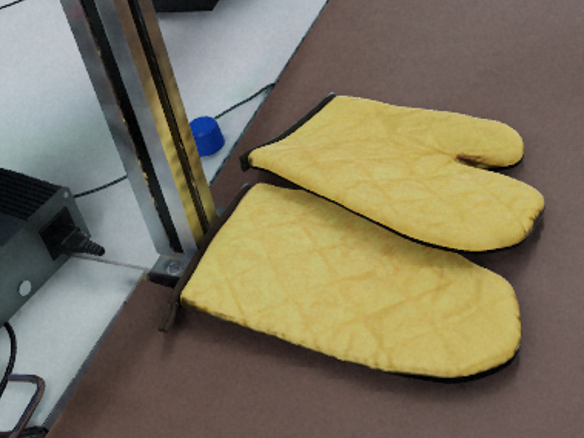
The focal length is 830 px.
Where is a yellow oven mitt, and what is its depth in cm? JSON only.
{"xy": [365, 144], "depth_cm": 65.0}
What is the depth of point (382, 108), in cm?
69.2
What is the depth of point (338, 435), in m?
0.491
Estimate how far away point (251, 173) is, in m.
0.694
